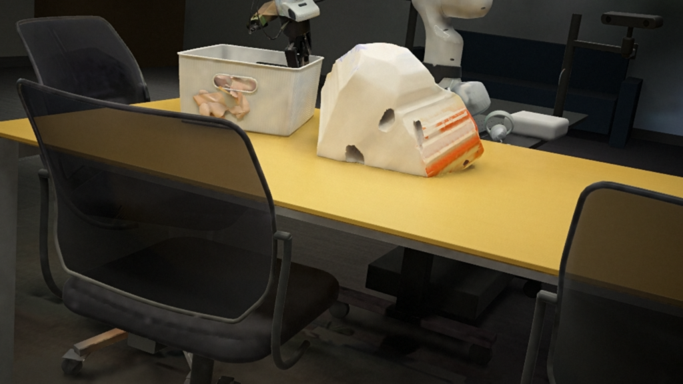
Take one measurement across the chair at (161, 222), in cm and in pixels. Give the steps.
Physical size ~ 61.3 cm
Edge pixels: (39, 147), (316, 317)
Size in the image = sqrt((316 - 39)**2 + (317 - 147)**2) = 325 px
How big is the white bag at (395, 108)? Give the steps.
Physical size ~ 34.7 cm
Edge pixels: (320, 94), (475, 123)
Size in the image = sqrt((475 - 320)**2 + (123 - 94)**2) = 158 px
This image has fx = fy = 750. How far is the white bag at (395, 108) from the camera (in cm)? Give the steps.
Depth = focal length * physical size / size in the image = 750 * 34.7 / 158 = 164.7 cm
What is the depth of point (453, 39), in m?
2.180
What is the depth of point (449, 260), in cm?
270.2
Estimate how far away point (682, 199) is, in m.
0.809
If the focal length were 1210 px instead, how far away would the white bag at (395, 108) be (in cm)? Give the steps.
Depth = focal length * physical size / size in the image = 1210 * 34.7 / 158 = 265.7 cm
